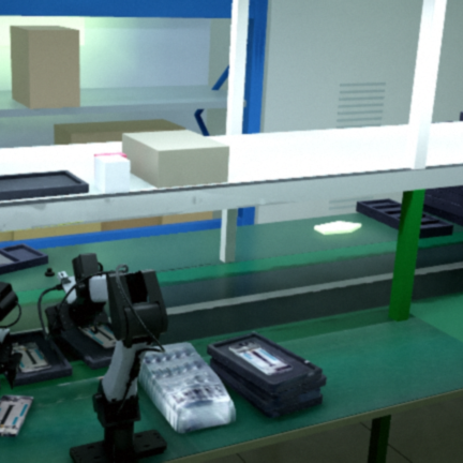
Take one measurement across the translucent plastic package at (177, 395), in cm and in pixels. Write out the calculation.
True size ≈ 16.9 cm
Edges: (158, 410), (213, 370)
Size in pixels = √((213 - 158)² + (410 - 370)²) = 68 px
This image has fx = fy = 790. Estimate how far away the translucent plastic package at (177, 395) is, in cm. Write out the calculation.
Distance = focal length · true size / size in pixels = 790 · 16.9 / 68 = 196.3 cm
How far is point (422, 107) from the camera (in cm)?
220.1
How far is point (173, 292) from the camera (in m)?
2.56
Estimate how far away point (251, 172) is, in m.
2.17
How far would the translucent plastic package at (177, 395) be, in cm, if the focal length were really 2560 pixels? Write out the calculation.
Distance = focal length · true size / size in pixels = 2560 · 16.9 / 68 = 636.2 cm
